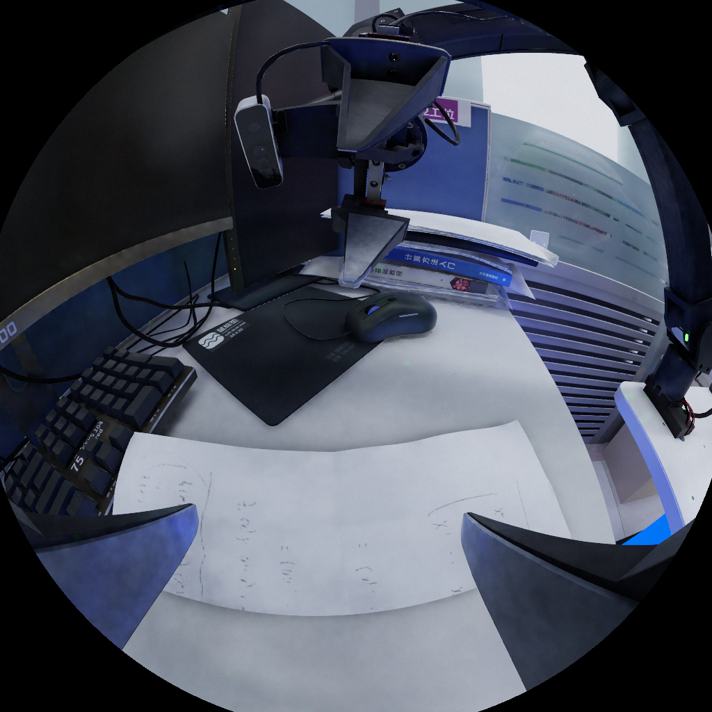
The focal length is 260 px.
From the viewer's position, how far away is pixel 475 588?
9.1 cm

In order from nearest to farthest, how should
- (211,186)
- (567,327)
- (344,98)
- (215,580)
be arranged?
(344,98), (215,580), (211,186), (567,327)

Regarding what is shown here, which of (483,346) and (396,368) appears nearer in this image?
(396,368)

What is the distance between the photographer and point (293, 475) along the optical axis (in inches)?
5.73

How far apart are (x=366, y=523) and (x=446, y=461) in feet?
0.212

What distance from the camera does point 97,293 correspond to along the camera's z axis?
0.231 metres

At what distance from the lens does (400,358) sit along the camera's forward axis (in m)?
0.273

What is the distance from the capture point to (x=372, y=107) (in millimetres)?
71

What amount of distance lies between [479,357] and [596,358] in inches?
34.02

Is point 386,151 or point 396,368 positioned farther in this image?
point 396,368

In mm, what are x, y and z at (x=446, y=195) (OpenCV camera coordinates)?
(212, -377, 505)

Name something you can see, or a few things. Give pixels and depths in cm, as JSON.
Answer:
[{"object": "mouse", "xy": [368, 320], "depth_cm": 28.2}, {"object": "papers", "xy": [445, 227], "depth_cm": 37.2}, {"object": "blue book", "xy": [418, 258], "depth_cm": 37.6}, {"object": "white book", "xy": [384, 271], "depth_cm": 40.3}]

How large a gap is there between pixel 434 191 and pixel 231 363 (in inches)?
22.25

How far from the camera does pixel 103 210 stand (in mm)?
120

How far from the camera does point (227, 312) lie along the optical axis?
1.220 feet

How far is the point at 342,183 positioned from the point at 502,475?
0.651m

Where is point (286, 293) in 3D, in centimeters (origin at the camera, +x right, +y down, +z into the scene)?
(-11.8, -10.7, 42.2)

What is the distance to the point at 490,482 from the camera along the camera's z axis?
0.455ft
